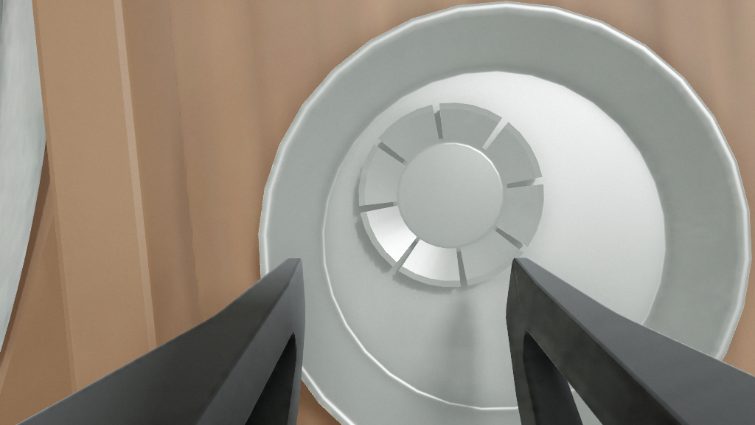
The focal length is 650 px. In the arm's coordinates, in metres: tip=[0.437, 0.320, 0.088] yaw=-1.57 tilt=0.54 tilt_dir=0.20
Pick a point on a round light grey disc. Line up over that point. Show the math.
Round light grey disc: pixel (464, 178)
Spot straight below the gripper: (413, 273)
Gap right in the picture ≈ 0.012 m
Gap up in the picture ≈ 0.021 m
Picture right, in the arm's axes = (cos(yaw), sin(yaw)) = (cos(-1.57), sin(-1.57)) = (0.001, -1.000)
Picture up, in the arm's axes = (-sin(yaw), cos(yaw)) = (1.000, 0.001)
Move = gap right * picture right + gap up * picture up = 0.012 * (0.001, -1.000) + 0.021 * (1.000, 0.001) = (0.021, -0.012) m
Target = tip + move = (0.437, 0.320) + (0.021, -0.012) = (0.458, 0.308) m
Length of the move = sqrt(0.021^2 + (-0.012)^2) = 0.024 m
Lined up to begin with (within 0.02 m)? 0.024 >= 0.02, so no
